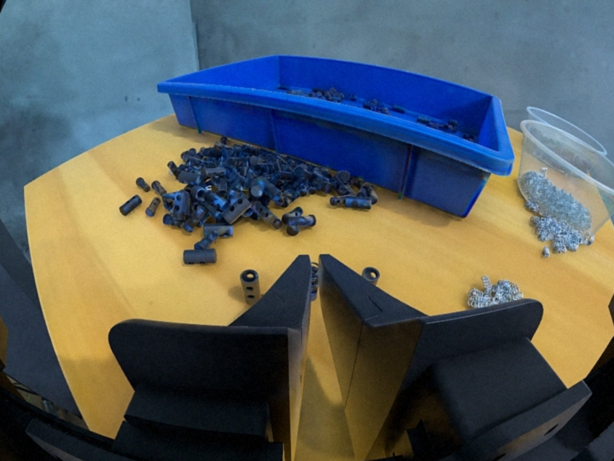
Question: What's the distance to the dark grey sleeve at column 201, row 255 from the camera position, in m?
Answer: About 0.148m.

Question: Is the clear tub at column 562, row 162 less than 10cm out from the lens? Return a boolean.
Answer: False

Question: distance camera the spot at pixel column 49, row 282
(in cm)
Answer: About 13.0cm.

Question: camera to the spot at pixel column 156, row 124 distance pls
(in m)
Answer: About 0.339m.

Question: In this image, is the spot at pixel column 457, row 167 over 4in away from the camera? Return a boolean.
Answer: True

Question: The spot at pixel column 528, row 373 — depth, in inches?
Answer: About 1.3in.

